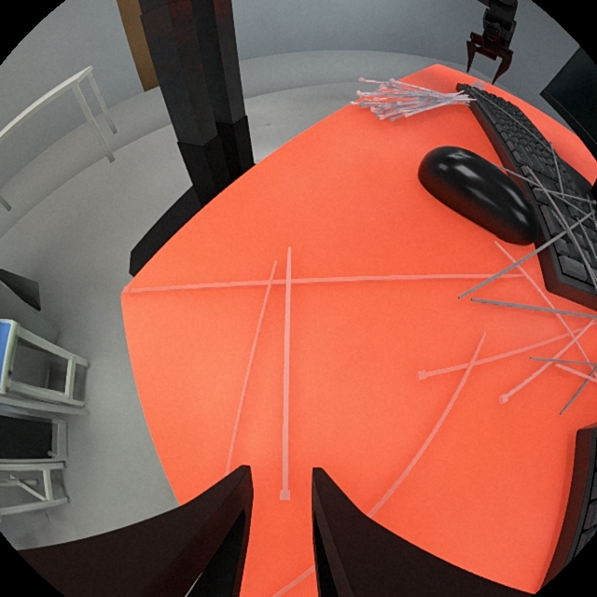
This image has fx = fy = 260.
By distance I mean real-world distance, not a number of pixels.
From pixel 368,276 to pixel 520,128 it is 14.6 inches.
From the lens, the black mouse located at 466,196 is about 5.6 inches away.
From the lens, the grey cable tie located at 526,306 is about 4.8 inches away.
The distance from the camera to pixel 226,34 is 10.9 inches.
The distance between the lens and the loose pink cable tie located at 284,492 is 3.5 inches.
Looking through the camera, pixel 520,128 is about 8.5 inches away.
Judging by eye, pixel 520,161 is 6.9 inches from the camera.
